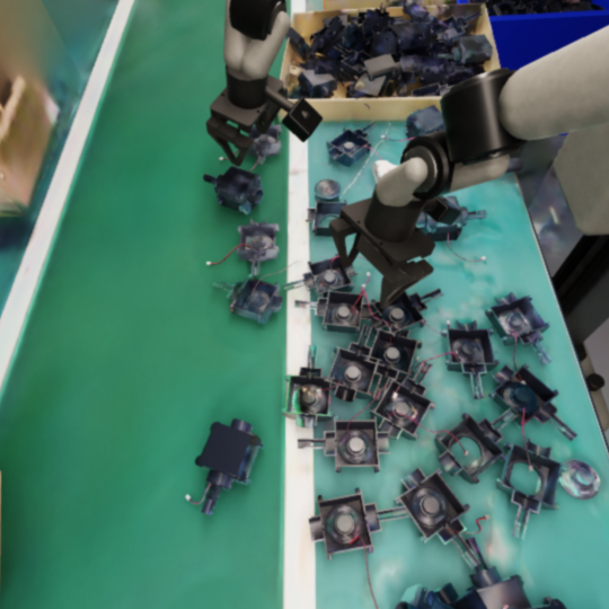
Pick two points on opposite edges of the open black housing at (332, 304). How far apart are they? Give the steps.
Actual size ≈ 7.0 cm
Opposite edges: (332, 287), (334, 331)
Apparent size = √((334 − 332)² + (331 − 287)²) = 44 px
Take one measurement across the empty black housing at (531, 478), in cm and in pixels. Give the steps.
Actual size ≈ 11.7 cm
Opposite edges: (515, 537), (540, 446)
Apparent size = √((540 − 515)² + (537 − 446)²) = 94 px
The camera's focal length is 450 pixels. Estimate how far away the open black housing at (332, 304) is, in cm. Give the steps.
Depth = focal length × actual size ÷ apparent size = 450 × 7.0 ÷ 44 = 71.6 cm
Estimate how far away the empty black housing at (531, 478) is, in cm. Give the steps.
Depth = focal length × actual size ÷ apparent size = 450 × 11.7 ÷ 94 = 56.0 cm
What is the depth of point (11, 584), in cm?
55.1
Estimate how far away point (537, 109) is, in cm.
31.1
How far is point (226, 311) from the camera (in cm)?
72.3
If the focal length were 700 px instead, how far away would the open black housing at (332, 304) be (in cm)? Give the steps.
Depth = focal length × actual size ÷ apparent size = 700 × 7.0 ÷ 44 = 111.4 cm
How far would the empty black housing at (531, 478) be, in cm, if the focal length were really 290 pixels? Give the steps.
Depth = focal length × actual size ÷ apparent size = 290 × 11.7 ÷ 94 = 36.1 cm
